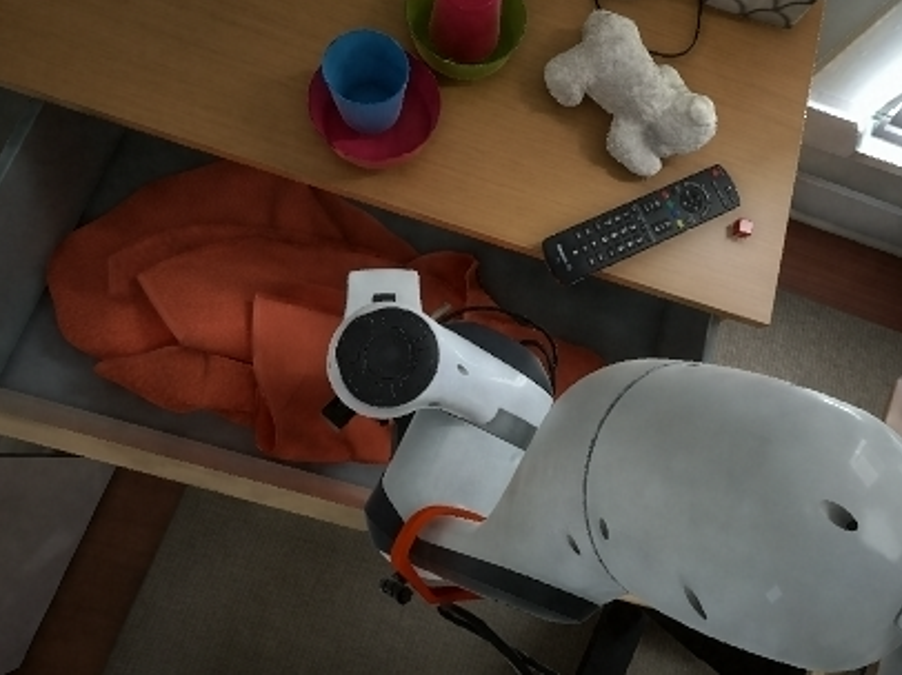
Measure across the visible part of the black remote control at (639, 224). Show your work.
True size ≈ 4.8 cm
Opposite edges: (630, 202), (650, 247)
Size in pixels = √((650 − 630)² + (247 − 202)²) = 49 px
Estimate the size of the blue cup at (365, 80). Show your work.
True size ≈ 9.2 cm
Opposite edges: (365, 29), (365, 132)
Size in pixels = 132 − 29 = 103 px
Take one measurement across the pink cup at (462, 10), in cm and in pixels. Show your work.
True size ≈ 6.3 cm
Opposite edges: (433, 9), (499, 12)
Size in pixels = √((499 − 433)² + (12 − 9)²) = 66 px
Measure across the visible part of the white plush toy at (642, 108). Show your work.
True size ≈ 15.1 cm
Opposite edges: (579, 44), (686, 154)
Size in pixels = √((686 − 579)² + (154 − 44)²) = 153 px
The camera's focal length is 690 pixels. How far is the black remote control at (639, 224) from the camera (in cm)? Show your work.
Depth = focal length × true size ÷ size in pixels = 690 × 4.8 ÷ 49 = 67.6 cm
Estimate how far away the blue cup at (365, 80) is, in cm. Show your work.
Depth = focal length × true size ÷ size in pixels = 690 × 9.2 ÷ 103 = 61.6 cm
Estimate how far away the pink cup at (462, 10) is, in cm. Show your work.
Depth = focal length × true size ÷ size in pixels = 690 × 6.3 ÷ 66 = 65.9 cm
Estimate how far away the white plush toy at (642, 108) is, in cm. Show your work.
Depth = focal length × true size ÷ size in pixels = 690 × 15.1 ÷ 153 = 68.1 cm
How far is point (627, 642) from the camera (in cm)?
118.7
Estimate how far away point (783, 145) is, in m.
0.76
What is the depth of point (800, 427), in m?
0.24
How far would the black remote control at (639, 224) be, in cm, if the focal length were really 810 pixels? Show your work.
Depth = focal length × true size ÷ size in pixels = 810 × 4.8 ÷ 49 = 79.3 cm
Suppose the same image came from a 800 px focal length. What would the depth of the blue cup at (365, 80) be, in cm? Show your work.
Depth = focal length × true size ÷ size in pixels = 800 × 9.2 ÷ 103 = 71.5 cm
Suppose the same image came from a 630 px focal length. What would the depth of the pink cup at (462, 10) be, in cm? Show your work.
Depth = focal length × true size ÷ size in pixels = 630 × 6.3 ÷ 66 = 60.1 cm
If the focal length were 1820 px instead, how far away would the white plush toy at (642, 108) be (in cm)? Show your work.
Depth = focal length × true size ÷ size in pixels = 1820 × 15.1 ÷ 153 = 179.6 cm
